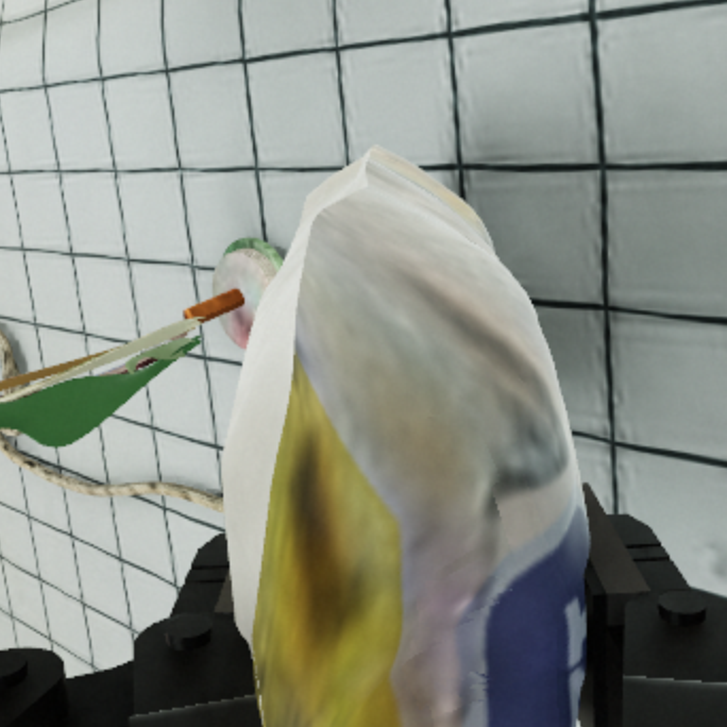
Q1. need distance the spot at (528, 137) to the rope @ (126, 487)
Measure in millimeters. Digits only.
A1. 283

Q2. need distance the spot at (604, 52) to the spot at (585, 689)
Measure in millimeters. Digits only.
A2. 187

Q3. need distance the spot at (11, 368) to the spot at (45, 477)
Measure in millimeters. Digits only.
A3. 59

